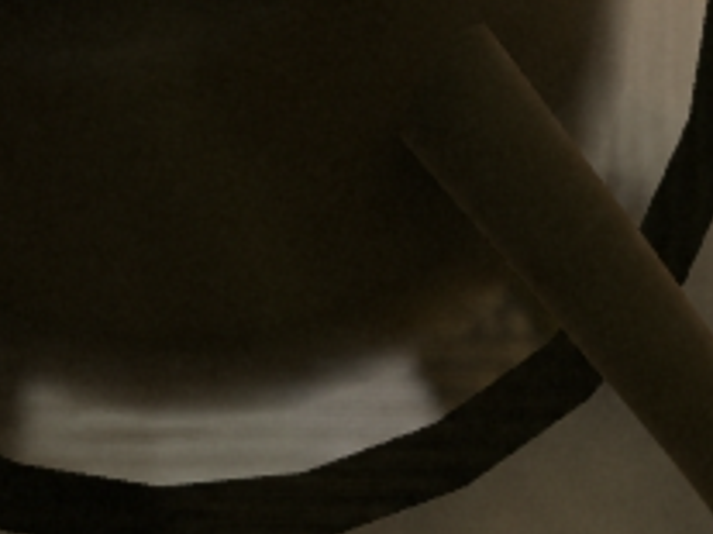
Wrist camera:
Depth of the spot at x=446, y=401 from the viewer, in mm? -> Approx. 75 millimeters
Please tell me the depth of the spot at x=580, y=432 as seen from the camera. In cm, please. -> Approx. 8.1 centimeters
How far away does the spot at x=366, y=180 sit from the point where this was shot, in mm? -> Approx. 61 millimeters
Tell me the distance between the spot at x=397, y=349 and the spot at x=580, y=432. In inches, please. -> Approx. 0.5 inches
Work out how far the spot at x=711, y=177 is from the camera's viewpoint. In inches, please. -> Approx. 3.1 inches
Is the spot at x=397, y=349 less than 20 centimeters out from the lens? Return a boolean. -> True
